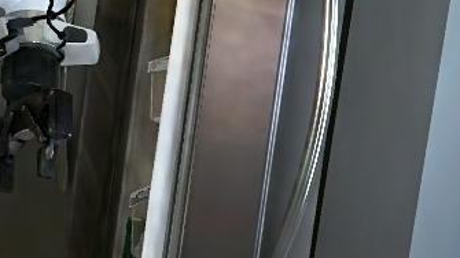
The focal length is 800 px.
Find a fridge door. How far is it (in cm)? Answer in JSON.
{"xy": [228, 73], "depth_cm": 93.6}
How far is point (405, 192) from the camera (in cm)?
120.3
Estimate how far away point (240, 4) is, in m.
0.931
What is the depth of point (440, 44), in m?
1.179
